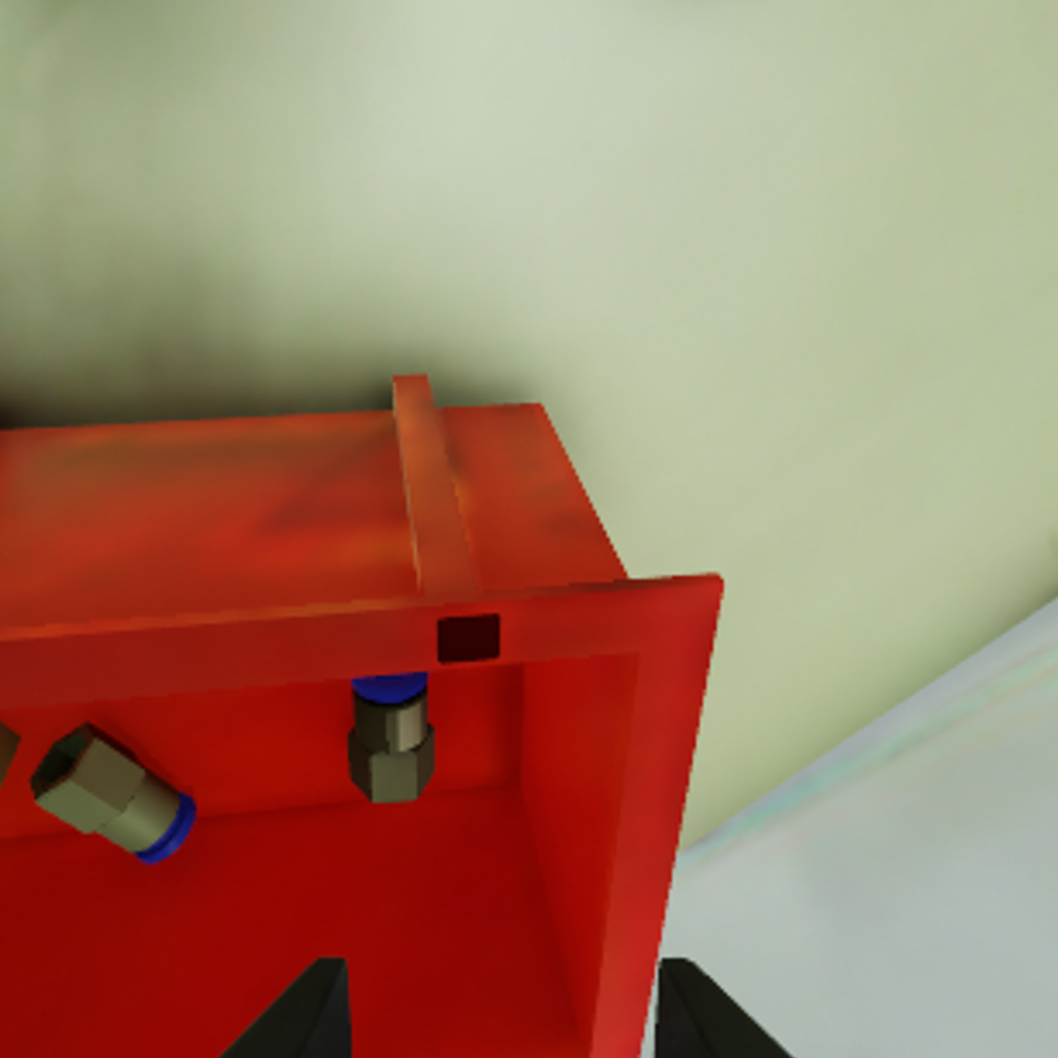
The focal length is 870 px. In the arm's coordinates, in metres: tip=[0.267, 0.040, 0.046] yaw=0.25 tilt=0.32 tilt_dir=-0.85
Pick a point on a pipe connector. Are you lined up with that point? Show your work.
Pipe connector: at (87, 801)
Going straight down, the gripper lands at: (425, 535)
Gap right in the image ≈ -0.067 m
Gap up in the image ≈ -0.044 m
Image right, in the arm's axes = (cos(yaw), sin(yaw)) = (cos(0.25), sin(0.25)) = (0.969, 0.247)
Image up, in the arm's axes = (-sin(yaw), cos(yaw)) = (-0.247, 0.969)
Move = gap right · image right + gap up · image up = -0.067 · (0.969, 0.247) + (-0.044) · (-0.247, 0.969) = (-0.054, -0.059) m
New position = tip + move = (0.267, 0.040) + (-0.054, -0.059) = (0.213, -0.019) m
Length of the move = √((-0.054)² + (-0.059)²) = 0.080 m
Lined up (within 0.02 m)? 0.080 ≥ 0.02, so no
